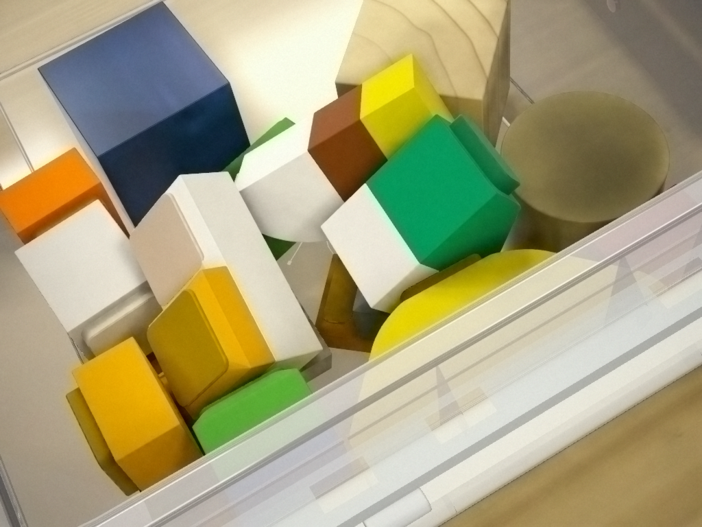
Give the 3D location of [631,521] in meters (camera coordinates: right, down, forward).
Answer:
(0.085, 0.078, 0.308)

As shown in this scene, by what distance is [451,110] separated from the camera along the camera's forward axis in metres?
0.34

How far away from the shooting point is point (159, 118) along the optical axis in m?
0.35

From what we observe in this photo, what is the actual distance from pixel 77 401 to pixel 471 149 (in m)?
0.13

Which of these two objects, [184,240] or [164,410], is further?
[184,240]

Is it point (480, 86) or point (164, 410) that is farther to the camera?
point (480, 86)

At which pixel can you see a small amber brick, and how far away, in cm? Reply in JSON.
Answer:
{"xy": [119, 414], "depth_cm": 27.3}

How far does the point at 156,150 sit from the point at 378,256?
107mm

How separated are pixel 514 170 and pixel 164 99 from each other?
0.405 ft

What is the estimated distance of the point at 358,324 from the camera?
0.33 m

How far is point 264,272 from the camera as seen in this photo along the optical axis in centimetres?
30.0

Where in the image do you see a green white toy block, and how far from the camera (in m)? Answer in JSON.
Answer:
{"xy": [391, 229], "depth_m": 0.287}

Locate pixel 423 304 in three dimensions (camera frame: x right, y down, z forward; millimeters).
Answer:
(20, 11, 280)

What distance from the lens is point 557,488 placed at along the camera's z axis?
12.46 inches

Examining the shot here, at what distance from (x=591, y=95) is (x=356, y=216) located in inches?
3.55

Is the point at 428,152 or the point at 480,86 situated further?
the point at 480,86

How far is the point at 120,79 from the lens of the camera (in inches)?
14.07

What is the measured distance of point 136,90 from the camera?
0.35 meters

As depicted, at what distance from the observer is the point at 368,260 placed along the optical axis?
0.29 metres
